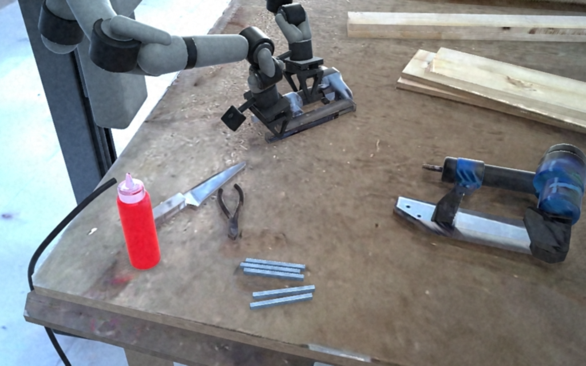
- Which object has the greater depth, the blue nail gun at (x=551, y=191) or pixel (x=135, y=82)?
= pixel (x=135, y=82)
- Which object has the greater depth, the long pale wooden board at (x=467, y=69) or the black handled pliers at (x=230, y=221)?
= long pale wooden board
- Which object has the greater depth, pixel (x=581, y=11) or pixel (x=242, y=269)?
= pixel (x=581, y=11)
